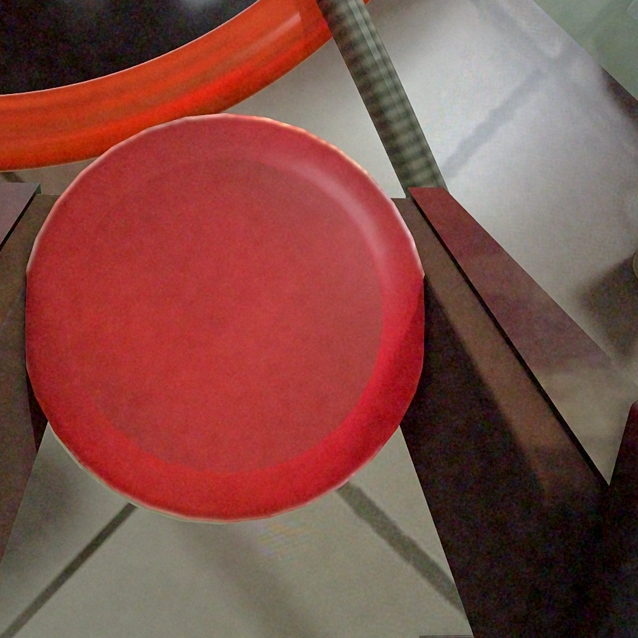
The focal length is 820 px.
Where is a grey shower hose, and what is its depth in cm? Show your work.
Position in the image: (376, 95)
Endpoints: (360, 94), (398, 76)
Span in the image = √((398 − 360)² + (94 − 76)²) = 42 px
Physical span ≈ 1.2 cm
Distance = focal length × physical span ÷ span in the image = 820 × 1.2 ÷ 42 = 23.4 cm
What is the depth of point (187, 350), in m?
0.061
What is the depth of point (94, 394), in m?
0.061
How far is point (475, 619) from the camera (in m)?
0.050
